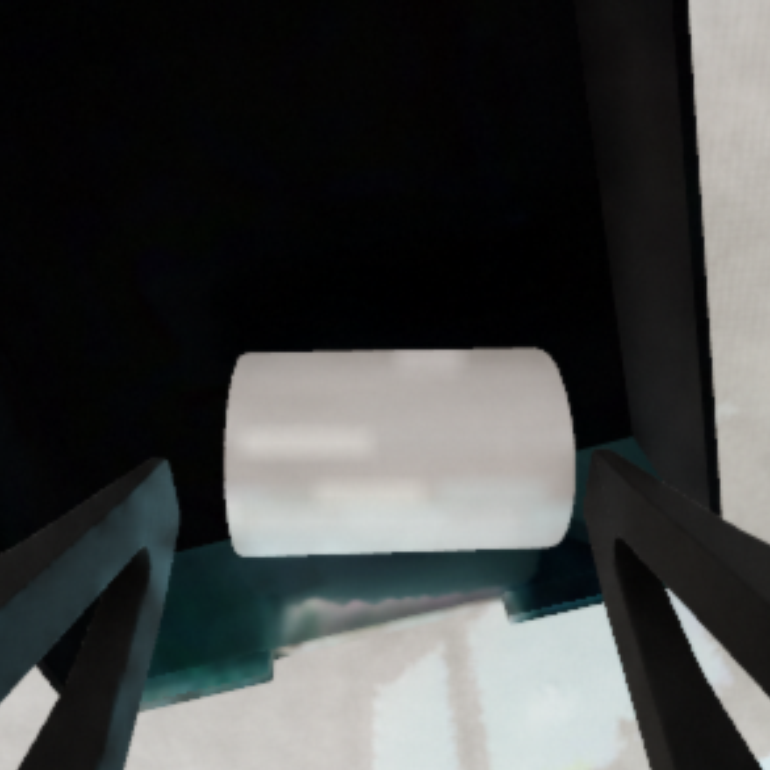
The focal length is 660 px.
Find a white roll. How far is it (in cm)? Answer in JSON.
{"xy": [382, 455], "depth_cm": 11.0}
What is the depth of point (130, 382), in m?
0.140
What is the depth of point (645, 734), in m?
0.094
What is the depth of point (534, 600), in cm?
12.2
